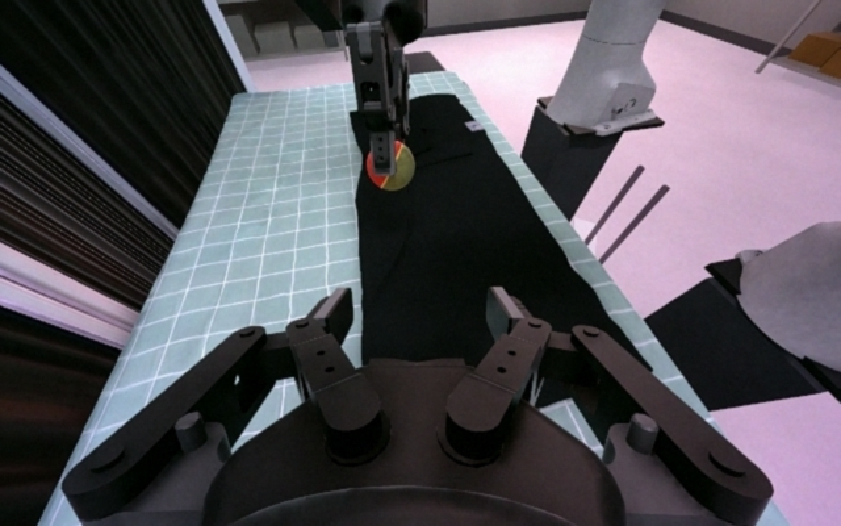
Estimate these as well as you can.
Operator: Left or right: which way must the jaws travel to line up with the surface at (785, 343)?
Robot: Pretty sure it's right.
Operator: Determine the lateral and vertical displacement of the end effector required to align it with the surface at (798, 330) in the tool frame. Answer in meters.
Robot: Go 0.393 meters to the right and 0.084 meters down.
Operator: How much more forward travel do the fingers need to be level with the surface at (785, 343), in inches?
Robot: Close to 4.5 inches.
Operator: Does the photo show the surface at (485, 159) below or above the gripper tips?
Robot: In the photo, the surface at (485, 159) is above the gripper tips.
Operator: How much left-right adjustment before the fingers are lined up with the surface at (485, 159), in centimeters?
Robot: 11.8 centimeters to the right or so.
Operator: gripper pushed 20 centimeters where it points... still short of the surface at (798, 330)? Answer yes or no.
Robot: No
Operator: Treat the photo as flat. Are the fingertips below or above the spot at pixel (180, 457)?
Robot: In the photo, the fingertips are above the spot at pixel (180, 457).
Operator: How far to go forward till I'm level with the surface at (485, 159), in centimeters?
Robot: That'd be 40.0 centimeters.
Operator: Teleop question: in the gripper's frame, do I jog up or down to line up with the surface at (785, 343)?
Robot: To aim directly at the surface at (785, 343), the end effector must shift, in its own frame, down.
